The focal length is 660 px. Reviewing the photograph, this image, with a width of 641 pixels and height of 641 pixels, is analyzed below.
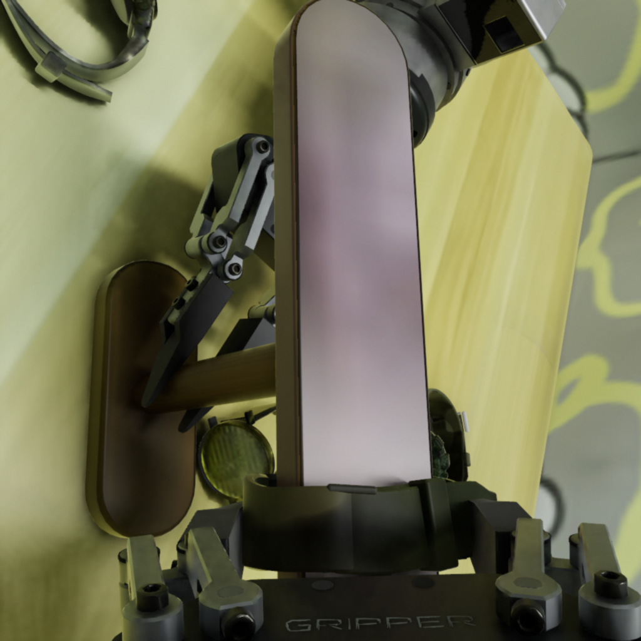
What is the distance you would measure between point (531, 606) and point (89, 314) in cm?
24.3

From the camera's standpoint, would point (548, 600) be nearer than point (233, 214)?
Yes

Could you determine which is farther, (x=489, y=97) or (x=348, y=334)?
(x=489, y=97)

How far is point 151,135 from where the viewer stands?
341mm

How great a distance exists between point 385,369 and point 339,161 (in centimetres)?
6.8

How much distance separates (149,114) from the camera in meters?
0.342

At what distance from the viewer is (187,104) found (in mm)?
361

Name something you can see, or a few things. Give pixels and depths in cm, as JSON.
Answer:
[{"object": "dark watch", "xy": [237, 437], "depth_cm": 31.2}]

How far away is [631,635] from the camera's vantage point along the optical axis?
0.107 metres

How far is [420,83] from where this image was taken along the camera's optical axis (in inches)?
12.66

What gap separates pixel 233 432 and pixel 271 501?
135 millimetres

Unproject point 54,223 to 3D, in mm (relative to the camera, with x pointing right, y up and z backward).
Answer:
(-120, 44, -297)

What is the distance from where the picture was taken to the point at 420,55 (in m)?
0.321

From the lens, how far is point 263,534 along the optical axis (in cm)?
18.0

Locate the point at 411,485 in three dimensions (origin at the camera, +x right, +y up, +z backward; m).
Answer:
(0.026, -0.047, -0.189)

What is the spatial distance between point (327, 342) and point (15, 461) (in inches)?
6.01

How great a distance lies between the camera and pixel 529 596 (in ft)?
0.364

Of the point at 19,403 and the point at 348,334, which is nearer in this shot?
the point at 348,334
